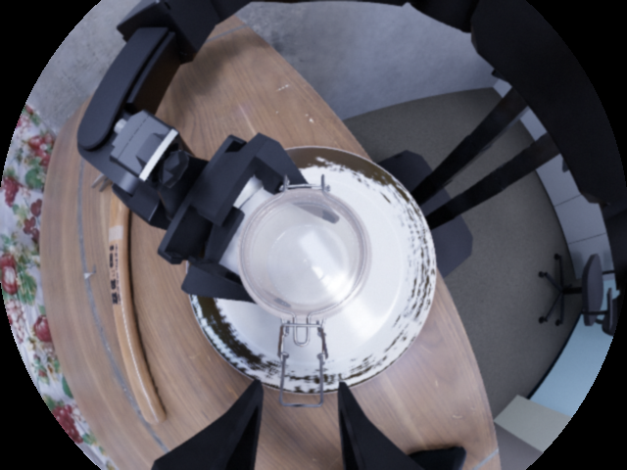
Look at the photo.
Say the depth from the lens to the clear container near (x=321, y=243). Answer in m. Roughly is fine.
About 0.11 m from the camera.
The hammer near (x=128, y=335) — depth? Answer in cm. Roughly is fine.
Roughly 18 cm from the viewpoint.
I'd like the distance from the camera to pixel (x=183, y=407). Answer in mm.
About 182 mm.
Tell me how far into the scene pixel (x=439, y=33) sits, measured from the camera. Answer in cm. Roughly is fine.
Maybe 72 cm.
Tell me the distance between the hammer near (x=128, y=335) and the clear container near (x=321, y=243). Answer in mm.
Roughly 267 mm in a straight line.
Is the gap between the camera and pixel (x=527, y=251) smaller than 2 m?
yes
